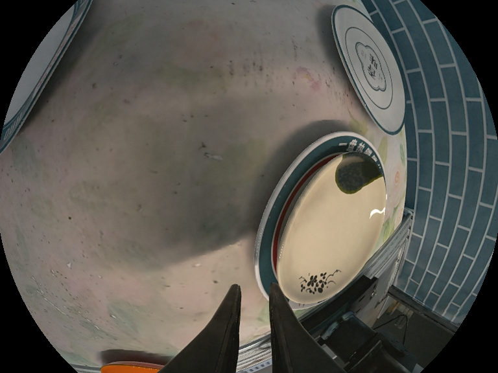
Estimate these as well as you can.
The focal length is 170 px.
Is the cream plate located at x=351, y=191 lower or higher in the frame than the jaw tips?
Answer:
Higher.
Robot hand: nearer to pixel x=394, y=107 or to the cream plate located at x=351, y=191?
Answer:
The cream plate located at x=351, y=191.
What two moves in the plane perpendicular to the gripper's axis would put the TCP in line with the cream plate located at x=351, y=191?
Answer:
Right: 9.2 cm, up: 3.2 cm.
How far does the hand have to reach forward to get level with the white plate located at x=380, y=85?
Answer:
13.9 cm.
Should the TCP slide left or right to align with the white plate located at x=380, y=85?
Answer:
Right.
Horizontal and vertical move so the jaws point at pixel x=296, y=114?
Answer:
Right: 2.9 cm, up: 9.7 cm.
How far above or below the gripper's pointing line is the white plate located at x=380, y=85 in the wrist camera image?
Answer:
Up: 15.8 cm.
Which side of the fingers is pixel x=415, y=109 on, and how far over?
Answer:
Right: 32.3 cm.
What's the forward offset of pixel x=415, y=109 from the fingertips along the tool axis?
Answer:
20.4 cm.
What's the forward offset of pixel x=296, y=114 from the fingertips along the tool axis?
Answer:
7.6 cm.
